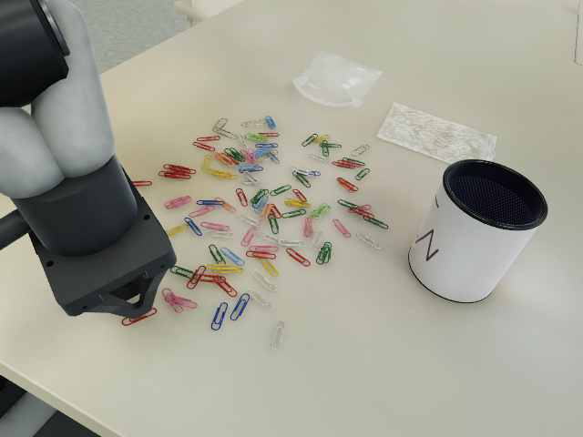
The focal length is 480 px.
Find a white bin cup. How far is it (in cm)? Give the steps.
Position in the image: (468, 197)
Edge pixels: (426, 288), (513, 169)
Size in pixels = √((513 − 426)² + (288 − 169)²) = 147 px
Actual size ≈ 12.7 cm
Depth = focal length × actual size / size in pixels = 480 × 12.7 / 147 = 41.5 cm
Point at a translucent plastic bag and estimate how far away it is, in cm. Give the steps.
Position in the image: (332, 84)
Edge pixels: (305, 70), (366, 93)
Size in pixels = √((366 − 305)² + (93 − 70)²) = 65 px
Actual size ≈ 9.1 cm
Depth = focal length × actual size / size in pixels = 480 × 9.1 / 65 = 67.2 cm
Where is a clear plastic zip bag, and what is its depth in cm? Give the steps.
Position in the image: (405, 129)
Edge pixels: (384, 120), (494, 156)
Size in pixels = √((494 − 384)² + (156 − 120)²) = 116 px
Actual size ≈ 14.5 cm
Depth = focal length × actual size / size in pixels = 480 × 14.5 / 116 = 60.0 cm
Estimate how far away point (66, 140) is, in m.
0.228
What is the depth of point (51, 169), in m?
0.230
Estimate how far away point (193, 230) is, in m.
0.438
